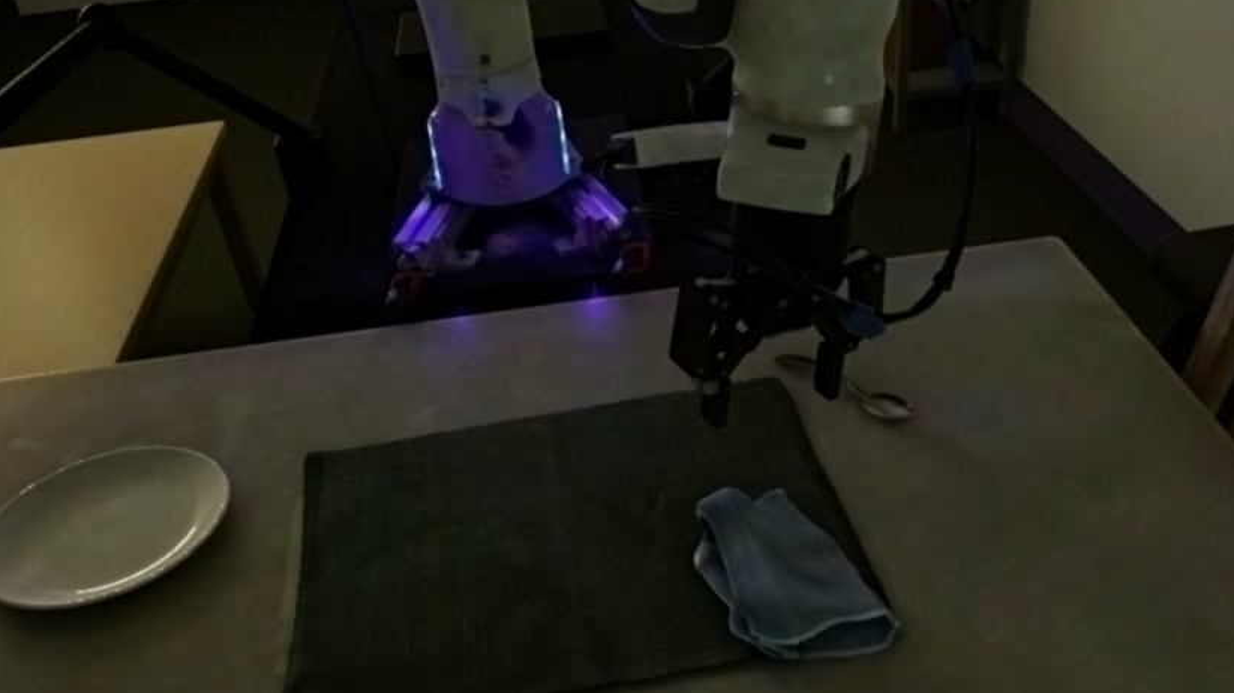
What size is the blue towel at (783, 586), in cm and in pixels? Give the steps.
Real span ≈ 15.5 cm
Edge pixels: (710, 495), (839, 656)
Apparent span = √((839 - 710)² + (656 - 495)²) = 206 px
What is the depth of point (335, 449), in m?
1.031
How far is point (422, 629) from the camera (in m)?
0.842
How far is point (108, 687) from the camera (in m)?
0.824
